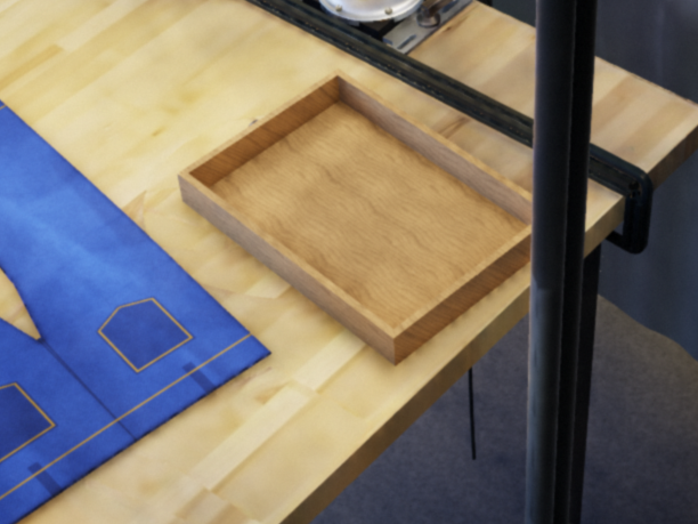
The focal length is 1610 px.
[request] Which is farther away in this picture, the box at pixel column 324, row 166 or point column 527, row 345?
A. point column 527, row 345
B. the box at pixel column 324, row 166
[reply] A
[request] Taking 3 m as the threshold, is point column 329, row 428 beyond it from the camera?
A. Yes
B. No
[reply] B
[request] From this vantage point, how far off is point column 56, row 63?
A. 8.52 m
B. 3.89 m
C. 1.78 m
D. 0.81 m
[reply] C
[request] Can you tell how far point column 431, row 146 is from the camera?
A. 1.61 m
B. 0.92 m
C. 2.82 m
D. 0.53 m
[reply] A
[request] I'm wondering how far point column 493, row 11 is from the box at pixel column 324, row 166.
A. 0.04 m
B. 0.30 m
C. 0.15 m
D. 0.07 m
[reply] B
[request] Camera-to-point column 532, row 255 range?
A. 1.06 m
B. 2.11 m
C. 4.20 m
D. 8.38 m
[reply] A
